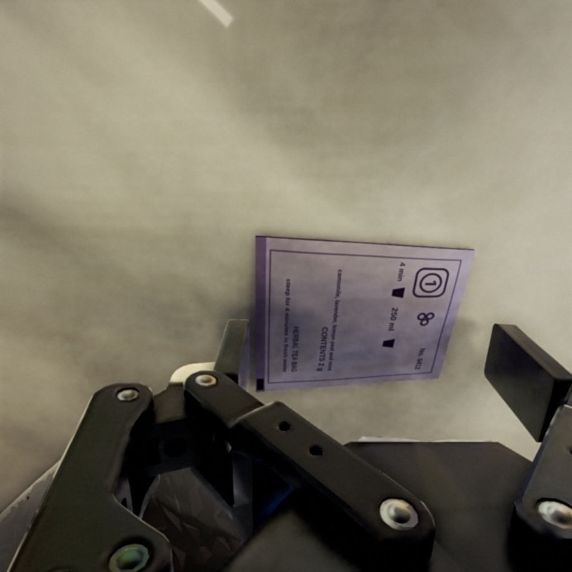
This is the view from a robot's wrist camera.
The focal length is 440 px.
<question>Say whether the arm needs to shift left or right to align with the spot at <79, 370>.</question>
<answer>left</answer>
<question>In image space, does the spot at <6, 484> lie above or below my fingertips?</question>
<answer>below</answer>
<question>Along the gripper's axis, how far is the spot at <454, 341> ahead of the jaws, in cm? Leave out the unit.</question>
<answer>0.5</answer>
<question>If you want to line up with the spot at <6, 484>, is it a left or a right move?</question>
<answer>left</answer>
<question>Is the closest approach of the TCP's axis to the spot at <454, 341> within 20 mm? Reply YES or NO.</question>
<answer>NO</answer>
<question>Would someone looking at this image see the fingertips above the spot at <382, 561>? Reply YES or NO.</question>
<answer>YES</answer>
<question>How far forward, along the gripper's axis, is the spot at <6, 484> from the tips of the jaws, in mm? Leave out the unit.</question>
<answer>23</answer>
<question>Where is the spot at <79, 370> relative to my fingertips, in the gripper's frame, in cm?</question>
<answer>11.5 to the left, 2.0 down and 0.8 forward</answer>
